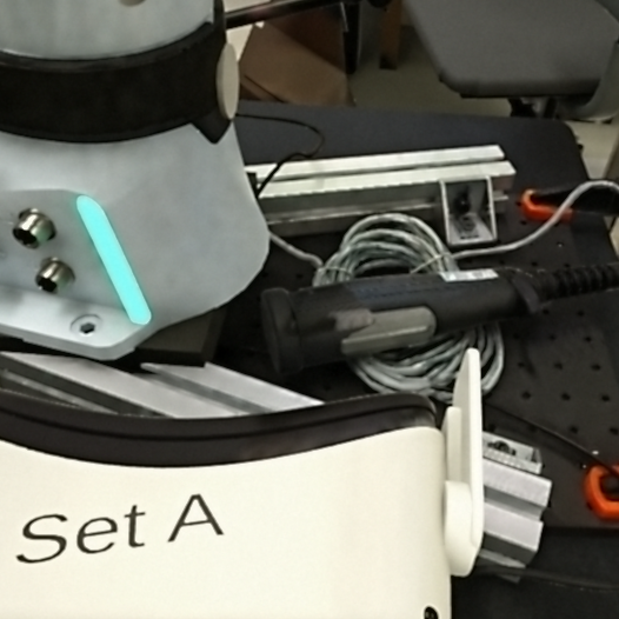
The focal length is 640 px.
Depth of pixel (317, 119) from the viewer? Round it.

roughly 64 cm

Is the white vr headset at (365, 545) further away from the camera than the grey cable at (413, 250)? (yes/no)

no

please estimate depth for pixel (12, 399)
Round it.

roughly 22 cm

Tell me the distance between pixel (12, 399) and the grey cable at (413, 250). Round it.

roughly 30 cm

